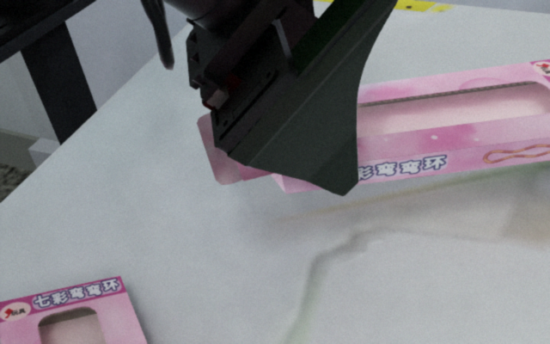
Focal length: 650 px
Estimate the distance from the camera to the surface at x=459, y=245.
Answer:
39.1 cm
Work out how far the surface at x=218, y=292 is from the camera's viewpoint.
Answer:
38.6 cm
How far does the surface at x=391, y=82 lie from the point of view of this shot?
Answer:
39.3 cm
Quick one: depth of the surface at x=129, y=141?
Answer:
51.2 cm
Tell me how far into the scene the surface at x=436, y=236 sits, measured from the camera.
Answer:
39.8 cm
